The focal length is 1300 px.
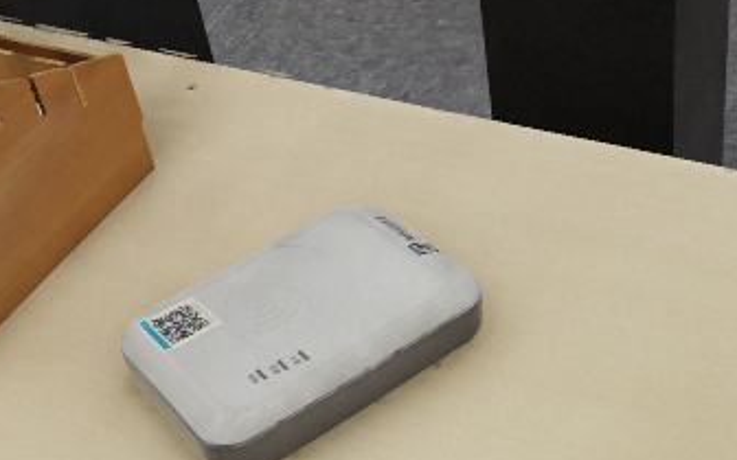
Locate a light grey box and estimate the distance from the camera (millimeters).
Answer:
(360,323), 502 millimeters

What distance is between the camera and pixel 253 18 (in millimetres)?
2238

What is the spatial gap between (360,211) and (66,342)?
13.4cm

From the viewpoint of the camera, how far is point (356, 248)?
53.7cm

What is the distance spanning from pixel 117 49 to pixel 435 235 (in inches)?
10.03

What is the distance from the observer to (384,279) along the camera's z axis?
52.0 centimetres

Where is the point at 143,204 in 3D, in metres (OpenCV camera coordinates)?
(-0.105, -0.011, 0.626)

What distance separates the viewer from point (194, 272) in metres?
0.582

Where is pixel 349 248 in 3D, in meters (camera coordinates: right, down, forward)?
(-0.007, 0.008, 0.538)

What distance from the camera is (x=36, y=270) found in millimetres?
586

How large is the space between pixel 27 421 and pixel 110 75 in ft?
0.544

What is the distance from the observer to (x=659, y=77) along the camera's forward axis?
2.864 feet

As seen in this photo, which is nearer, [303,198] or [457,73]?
[303,198]

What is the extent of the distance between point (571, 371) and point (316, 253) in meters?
0.116

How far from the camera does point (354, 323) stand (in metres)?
0.502

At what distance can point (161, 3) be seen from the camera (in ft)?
3.902
